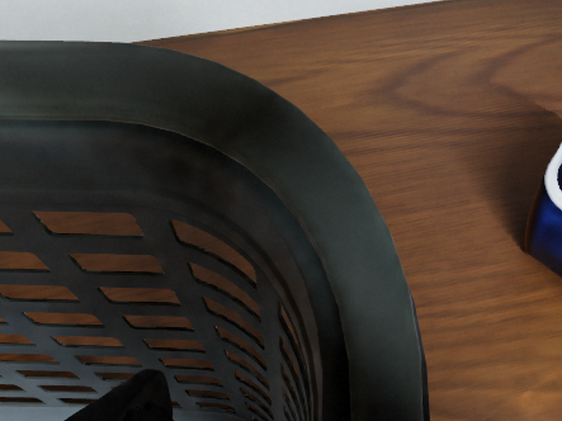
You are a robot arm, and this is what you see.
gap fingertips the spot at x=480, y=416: 11.2 in
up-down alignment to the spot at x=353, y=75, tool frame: 1.6 in down
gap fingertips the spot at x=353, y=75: 16.1 in
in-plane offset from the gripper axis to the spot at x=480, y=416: 2.3 in right / 7.8 in down
